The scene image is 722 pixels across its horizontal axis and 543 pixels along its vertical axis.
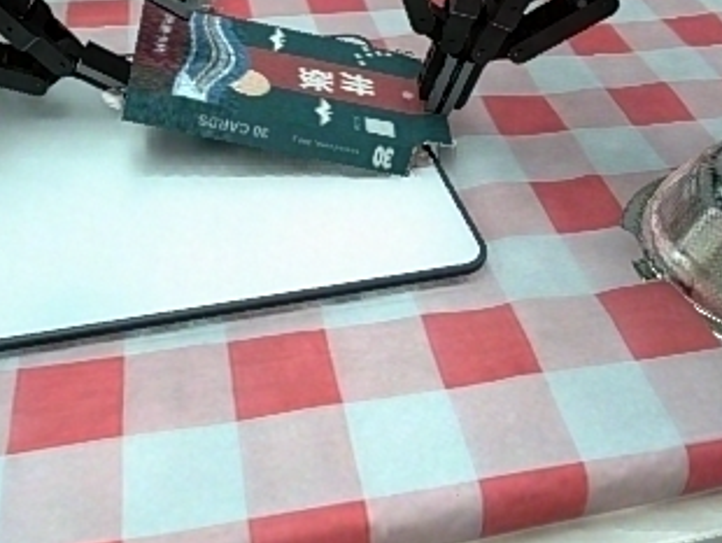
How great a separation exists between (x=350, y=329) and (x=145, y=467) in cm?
10.0

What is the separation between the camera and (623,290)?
375 millimetres

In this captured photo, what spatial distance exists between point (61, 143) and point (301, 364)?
19.4cm

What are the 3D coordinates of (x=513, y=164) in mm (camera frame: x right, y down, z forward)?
(82, -58, 444)

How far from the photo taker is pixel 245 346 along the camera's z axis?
13.65 inches

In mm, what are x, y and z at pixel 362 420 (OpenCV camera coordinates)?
(0, 56, 321)

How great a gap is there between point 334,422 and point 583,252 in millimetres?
153

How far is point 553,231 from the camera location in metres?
0.407

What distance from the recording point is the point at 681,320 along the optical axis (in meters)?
0.364

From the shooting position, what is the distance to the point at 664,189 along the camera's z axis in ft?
1.307

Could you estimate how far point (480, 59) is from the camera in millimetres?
422

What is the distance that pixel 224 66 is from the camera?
430mm

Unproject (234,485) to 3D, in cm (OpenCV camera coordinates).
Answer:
(-4.5, 7.5, 30.0)

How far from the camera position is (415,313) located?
14.30 inches

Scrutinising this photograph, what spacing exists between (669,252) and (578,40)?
22.6 centimetres

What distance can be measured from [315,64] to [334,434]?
0.226 metres

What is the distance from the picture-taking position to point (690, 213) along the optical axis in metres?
0.373

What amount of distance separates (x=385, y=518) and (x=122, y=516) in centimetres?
9.0
